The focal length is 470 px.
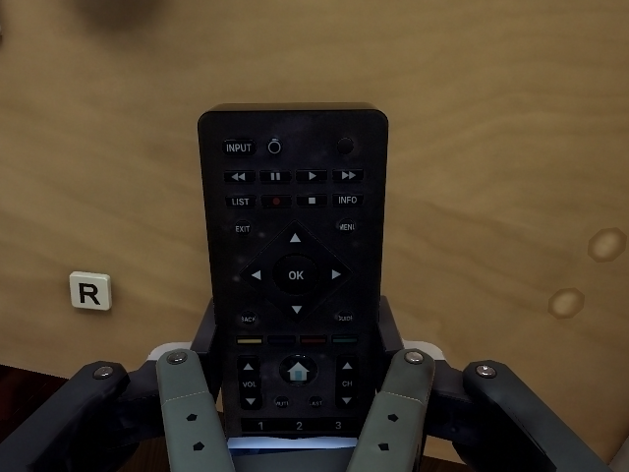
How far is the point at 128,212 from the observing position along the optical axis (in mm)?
219

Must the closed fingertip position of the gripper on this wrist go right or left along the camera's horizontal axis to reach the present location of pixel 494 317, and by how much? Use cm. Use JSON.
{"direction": "right", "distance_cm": 9.7}

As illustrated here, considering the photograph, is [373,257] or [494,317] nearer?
[373,257]

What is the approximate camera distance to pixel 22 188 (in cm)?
21.5

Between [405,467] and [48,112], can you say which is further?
[48,112]

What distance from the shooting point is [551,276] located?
0.232 m

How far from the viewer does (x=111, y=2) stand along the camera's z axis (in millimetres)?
185

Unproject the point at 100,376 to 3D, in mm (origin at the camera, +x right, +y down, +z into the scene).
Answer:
(-57, 37, 125)

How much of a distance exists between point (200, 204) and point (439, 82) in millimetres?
117

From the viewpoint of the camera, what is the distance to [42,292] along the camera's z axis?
9.27 inches

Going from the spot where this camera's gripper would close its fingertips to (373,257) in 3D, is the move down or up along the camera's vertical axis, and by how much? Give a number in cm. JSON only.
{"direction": "up", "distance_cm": 2.4}

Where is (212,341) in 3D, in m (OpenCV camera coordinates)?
(-0.031, 0.033, 0.146)

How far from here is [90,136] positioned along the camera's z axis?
20.5 cm

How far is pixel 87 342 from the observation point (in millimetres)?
247

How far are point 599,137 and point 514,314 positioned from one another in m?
0.091

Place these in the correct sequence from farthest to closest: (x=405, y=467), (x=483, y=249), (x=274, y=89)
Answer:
(x=483, y=249) > (x=274, y=89) > (x=405, y=467)

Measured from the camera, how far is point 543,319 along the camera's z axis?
9.50 inches

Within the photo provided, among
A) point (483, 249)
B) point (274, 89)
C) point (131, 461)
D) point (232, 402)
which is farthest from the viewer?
point (131, 461)

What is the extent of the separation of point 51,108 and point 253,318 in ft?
0.432

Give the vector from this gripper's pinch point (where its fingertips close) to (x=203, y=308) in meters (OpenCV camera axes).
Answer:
(-0.050, 0.006, 0.056)

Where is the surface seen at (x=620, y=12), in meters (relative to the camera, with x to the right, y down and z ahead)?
(0.120, -0.088, 0.187)

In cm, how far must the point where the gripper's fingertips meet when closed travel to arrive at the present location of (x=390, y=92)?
9.9

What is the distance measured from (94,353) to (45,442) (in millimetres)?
158

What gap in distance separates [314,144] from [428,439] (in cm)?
20.8

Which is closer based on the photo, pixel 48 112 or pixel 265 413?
pixel 265 413

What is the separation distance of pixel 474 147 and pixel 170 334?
6.86 inches

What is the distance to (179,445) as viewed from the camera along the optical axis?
0.321ft
